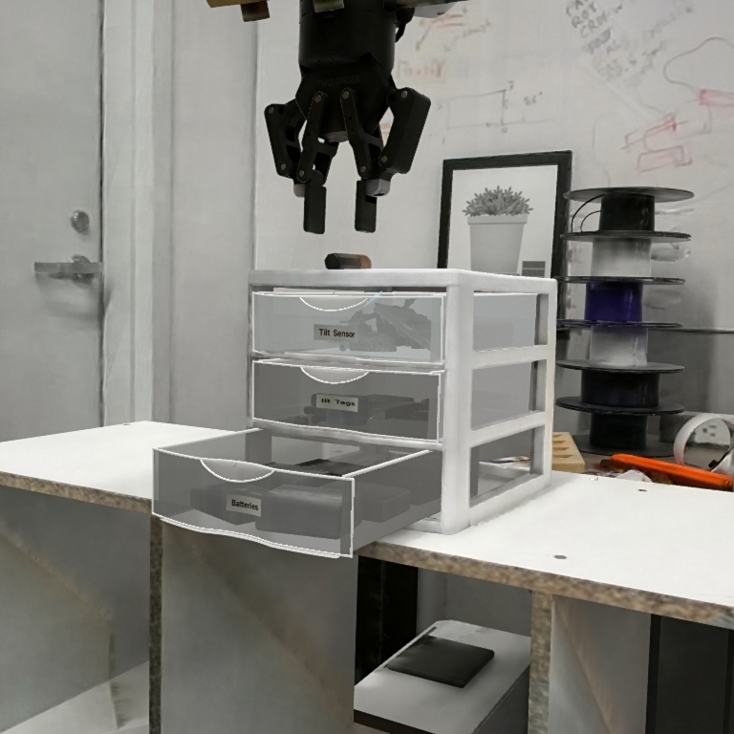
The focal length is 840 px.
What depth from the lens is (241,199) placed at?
195.9cm

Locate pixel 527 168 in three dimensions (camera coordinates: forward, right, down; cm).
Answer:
(161.9, 31.0, -38.4)

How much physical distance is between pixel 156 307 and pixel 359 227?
1189mm

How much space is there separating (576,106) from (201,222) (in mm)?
828

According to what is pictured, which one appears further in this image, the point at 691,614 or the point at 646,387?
the point at 646,387

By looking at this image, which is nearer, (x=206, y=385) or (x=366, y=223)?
(x=366, y=223)

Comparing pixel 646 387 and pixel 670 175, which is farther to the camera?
pixel 670 175

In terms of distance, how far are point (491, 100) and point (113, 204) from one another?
80.5 centimetres

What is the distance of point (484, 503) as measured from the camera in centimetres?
59.0

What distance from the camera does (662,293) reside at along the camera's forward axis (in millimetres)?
1509

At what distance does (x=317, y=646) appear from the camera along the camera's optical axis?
2.734 ft

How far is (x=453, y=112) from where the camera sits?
5.602ft

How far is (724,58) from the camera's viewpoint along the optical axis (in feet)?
4.709

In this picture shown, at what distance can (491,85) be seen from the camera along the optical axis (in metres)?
1.661

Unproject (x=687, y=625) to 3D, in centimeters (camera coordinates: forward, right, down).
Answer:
(151.7, 58.2, 46.9)

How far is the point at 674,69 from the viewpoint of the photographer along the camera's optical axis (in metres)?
1.479

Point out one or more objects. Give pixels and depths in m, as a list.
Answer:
- spool (634, 253): 1.294 m

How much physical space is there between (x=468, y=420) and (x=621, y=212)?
2.804ft
